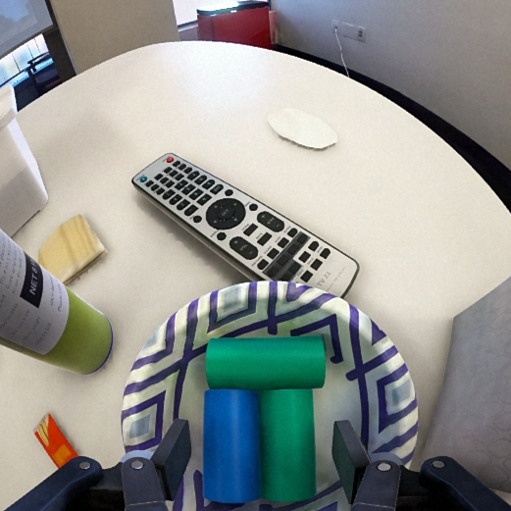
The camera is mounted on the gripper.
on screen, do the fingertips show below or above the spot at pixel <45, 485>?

Above

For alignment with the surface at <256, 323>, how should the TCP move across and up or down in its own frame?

0.2 in to the left, then 2.0 in up

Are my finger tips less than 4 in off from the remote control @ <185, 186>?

No

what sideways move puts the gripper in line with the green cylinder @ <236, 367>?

0.5 in to the left

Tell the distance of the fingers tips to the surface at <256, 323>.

~2.5 in

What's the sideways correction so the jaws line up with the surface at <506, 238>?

9.4 in to the right

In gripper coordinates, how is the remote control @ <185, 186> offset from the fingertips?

2.5 in to the left, then 5.9 in up, then 3.5 in forward

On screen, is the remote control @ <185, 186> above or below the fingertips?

Above

